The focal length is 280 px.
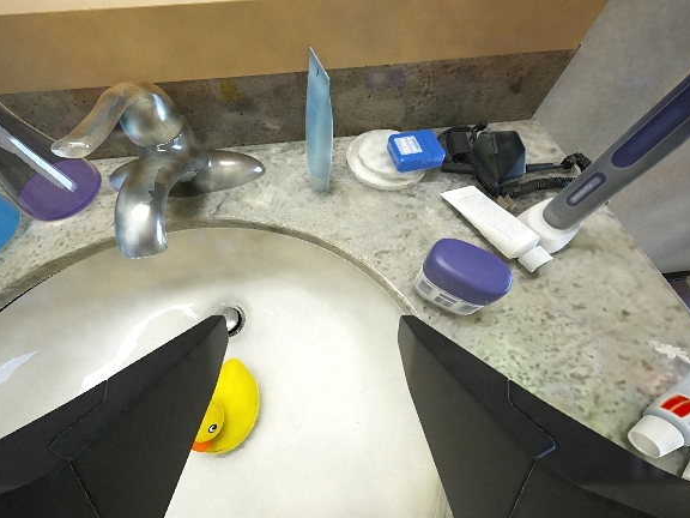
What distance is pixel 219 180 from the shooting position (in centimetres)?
28.4

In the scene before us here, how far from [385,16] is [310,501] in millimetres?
442

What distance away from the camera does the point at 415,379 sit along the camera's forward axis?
0.08 metres

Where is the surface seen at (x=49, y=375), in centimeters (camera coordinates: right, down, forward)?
(-32.5, 12.7, 27.4)

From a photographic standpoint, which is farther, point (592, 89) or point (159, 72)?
point (592, 89)

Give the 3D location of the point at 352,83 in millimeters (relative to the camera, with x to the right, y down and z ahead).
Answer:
(4, -184, 293)

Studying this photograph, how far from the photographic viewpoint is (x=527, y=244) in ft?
0.83

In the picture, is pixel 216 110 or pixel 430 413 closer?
pixel 430 413

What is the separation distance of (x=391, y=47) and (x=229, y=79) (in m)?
0.16

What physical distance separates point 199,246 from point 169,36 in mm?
209

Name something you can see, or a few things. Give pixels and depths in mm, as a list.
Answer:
- faucet handle (153,108): 209 mm
- pump bottle (29,188): 225 mm
- blue floss container (401,150): 292 mm

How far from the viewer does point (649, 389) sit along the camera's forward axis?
0.753 ft

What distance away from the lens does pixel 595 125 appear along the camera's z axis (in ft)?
1.45

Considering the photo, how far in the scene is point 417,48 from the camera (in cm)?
27.8

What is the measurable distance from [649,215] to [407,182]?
0.78 meters

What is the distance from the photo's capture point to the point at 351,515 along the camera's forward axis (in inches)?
9.54

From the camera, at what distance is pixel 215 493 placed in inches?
10.29
